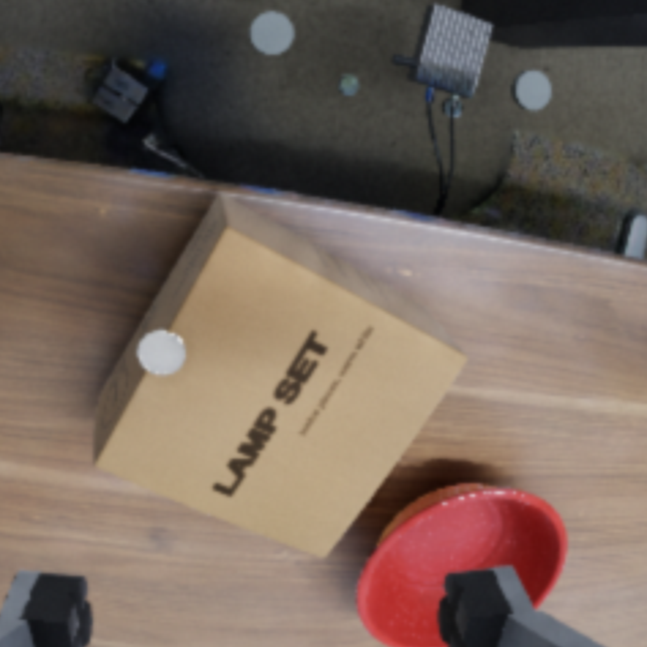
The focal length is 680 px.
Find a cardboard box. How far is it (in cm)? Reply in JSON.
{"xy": [345, 397], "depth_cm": 35.1}
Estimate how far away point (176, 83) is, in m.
1.21
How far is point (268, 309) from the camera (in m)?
0.33
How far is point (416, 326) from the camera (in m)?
0.35
